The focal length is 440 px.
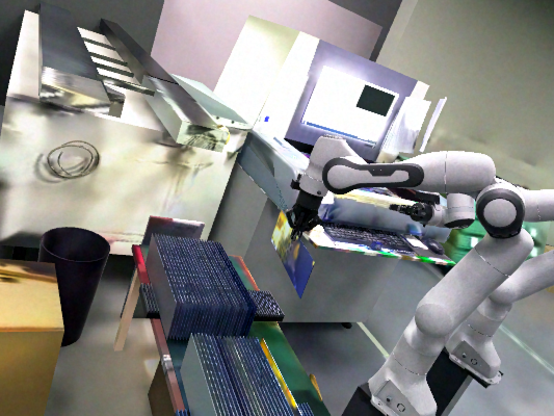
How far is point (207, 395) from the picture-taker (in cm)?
92.0

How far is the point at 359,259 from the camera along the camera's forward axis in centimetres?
219.1

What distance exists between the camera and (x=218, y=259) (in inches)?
56.71

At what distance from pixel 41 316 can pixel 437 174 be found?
1118 millimetres

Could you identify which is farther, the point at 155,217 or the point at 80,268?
the point at 155,217

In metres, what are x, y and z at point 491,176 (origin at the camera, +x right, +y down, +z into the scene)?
(0.526, -0.078, 1.098)

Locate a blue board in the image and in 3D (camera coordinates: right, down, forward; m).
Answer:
(295, 266), at (0.056, 0.180, 1.346)

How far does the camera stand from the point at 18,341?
1.122 m

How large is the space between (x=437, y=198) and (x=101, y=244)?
4.218 feet

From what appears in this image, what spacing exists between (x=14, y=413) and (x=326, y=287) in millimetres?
1394

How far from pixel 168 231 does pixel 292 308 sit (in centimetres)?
75.1

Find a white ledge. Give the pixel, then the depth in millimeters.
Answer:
(325, 239), 1661 millimeters

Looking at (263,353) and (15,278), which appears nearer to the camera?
(263,353)

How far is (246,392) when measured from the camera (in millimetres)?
965

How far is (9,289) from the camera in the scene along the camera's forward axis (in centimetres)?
122.9

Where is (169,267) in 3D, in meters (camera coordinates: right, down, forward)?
(-0.314, 0.175, 1.281)

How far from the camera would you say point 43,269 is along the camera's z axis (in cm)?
135.8

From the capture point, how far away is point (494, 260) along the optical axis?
43.72 inches

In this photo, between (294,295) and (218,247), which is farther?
(294,295)
